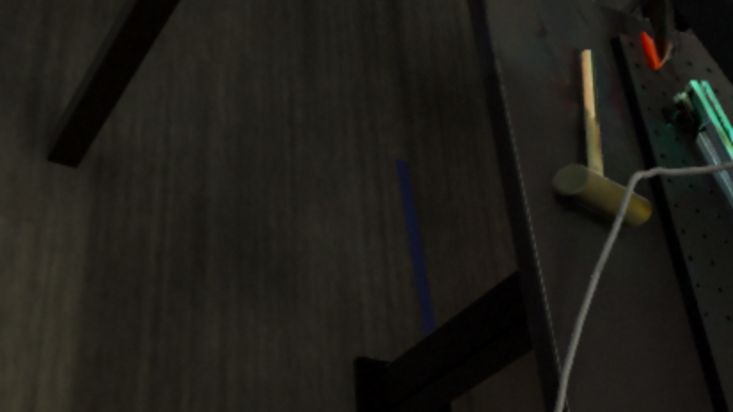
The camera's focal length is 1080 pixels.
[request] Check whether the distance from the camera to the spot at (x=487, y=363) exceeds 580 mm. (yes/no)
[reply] Yes
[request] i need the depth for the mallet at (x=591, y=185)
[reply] Around 850 mm
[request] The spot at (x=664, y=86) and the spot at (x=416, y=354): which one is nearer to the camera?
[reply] The spot at (x=664, y=86)
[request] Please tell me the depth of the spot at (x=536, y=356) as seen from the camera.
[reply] Around 799 mm
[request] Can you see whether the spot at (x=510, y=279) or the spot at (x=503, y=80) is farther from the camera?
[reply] The spot at (x=510, y=279)
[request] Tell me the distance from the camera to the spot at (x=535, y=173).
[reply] Around 869 mm
